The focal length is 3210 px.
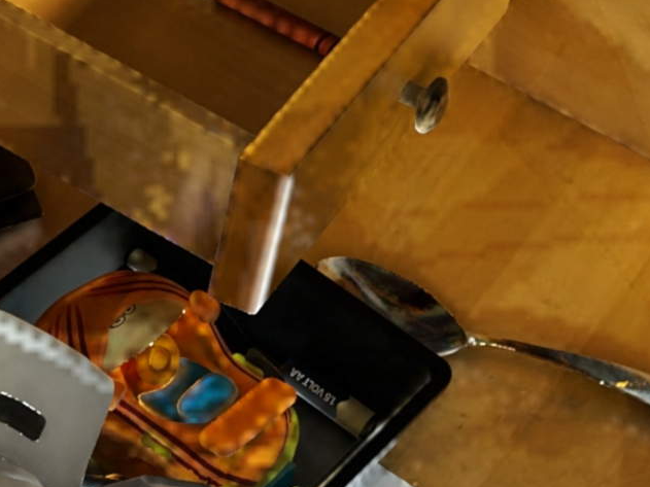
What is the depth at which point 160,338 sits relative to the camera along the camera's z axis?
130.1 centimetres

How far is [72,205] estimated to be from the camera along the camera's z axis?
1430mm

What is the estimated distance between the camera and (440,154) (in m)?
1.49

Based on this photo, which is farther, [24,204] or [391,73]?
[24,204]

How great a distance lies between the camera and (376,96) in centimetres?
120.1

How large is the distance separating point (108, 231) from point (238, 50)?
13.1cm

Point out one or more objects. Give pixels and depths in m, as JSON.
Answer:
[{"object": "metal spoon", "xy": [408, 304], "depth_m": 1.419}, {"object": "red stick", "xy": [308, 38], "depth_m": 1.283}]

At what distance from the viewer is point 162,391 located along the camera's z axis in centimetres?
130.3

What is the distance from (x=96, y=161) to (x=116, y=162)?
1.0cm

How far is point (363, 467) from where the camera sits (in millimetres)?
1296

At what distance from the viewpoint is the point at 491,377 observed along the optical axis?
1.41 metres

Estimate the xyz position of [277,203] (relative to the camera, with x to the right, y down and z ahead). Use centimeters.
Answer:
(-1.7, -1.4, 115.6)

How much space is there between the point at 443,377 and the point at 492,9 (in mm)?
155

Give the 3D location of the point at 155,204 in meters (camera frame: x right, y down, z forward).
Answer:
(-0.064, -0.015, 1.207)

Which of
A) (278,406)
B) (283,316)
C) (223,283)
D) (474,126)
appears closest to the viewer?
(223,283)

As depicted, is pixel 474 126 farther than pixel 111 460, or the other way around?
pixel 474 126

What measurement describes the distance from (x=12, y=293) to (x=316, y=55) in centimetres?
16.4

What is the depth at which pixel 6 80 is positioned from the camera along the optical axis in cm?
120.6
